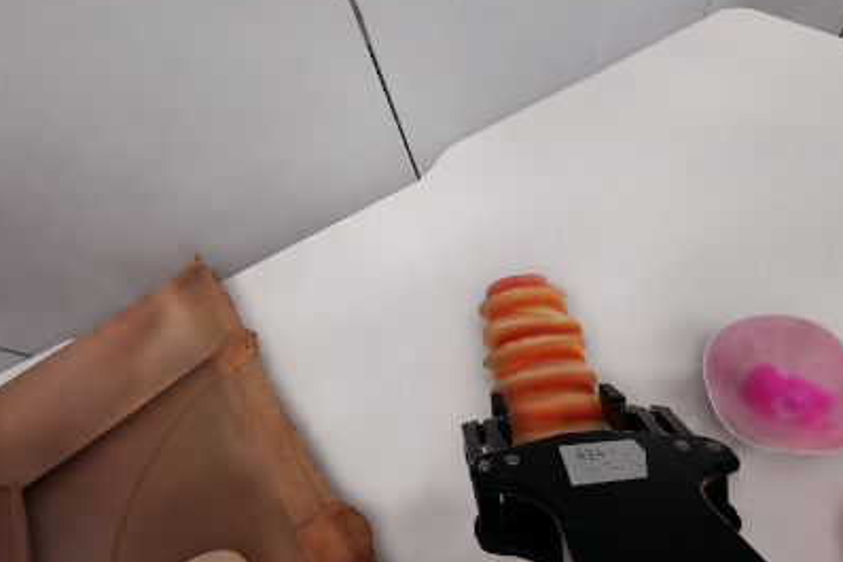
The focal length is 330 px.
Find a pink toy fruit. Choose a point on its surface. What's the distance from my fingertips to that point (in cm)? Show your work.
Where the fingertips would meet: pixel (552, 406), depth ≈ 18.1 cm
Pink toy fruit: pixel (761, 389), depth ≈ 15.3 cm
Ahead = object depth - fingertip depth = 15.3 - 18.1 = -2.8 cm
Right of the fingertips ≈ 9.0 cm
Down from the fingertips ≈ -1.8 cm
Distance = √(ahead² + right² + down²) = √((-2.8)² + 9.0² + (-1.8)²) = 9.6 cm
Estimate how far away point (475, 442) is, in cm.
14.0
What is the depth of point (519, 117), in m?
0.358
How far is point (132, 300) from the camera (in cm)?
30.7
